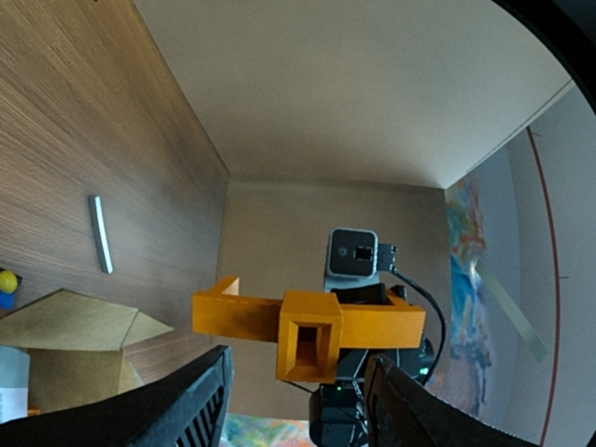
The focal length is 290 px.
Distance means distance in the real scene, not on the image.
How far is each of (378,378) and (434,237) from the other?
938 mm

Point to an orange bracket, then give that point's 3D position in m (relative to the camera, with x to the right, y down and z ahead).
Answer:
(313, 340), at (0.007, 0.052, 0.120)

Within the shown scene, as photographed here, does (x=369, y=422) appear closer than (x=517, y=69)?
Yes

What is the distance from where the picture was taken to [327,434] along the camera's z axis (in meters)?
0.236

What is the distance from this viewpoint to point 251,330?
118 mm

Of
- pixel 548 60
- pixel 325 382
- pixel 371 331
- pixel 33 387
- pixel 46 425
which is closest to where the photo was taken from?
pixel 46 425

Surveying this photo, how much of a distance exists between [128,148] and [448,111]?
2.018ft

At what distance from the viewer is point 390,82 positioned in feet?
1.559

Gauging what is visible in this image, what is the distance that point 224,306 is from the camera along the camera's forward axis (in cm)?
11.8

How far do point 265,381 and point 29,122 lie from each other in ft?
2.930

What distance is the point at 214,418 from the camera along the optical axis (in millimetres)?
69

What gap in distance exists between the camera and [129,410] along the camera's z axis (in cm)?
4.0

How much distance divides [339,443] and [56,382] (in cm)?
27.6

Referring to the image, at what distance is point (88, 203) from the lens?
305 mm

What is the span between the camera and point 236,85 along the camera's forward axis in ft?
1.712

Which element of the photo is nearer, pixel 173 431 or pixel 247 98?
pixel 173 431

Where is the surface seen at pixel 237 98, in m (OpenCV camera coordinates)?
(-0.129, -0.266, 0.563)

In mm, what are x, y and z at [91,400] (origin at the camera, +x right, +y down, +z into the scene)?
(-164, 140, 156)
